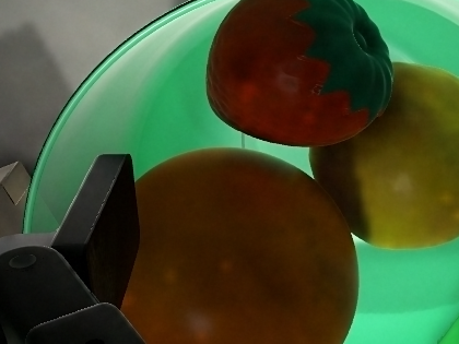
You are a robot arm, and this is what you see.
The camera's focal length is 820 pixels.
Along the tool axis, the spot at (262, 2) sits beyond the tool tip by 3.1 centimeters.
The TCP, moving up or down in the tool frame to center on the spot at (262, 2), needs to go 3.0 centimeters up.
Seen from the camera, the spot at (167, 184) lies at a depth of 20.6 centimeters.
The gripper is lined up with the spot at (167, 184) once it moves 3.8 centimeters to the left and 1.5 centimeters down.
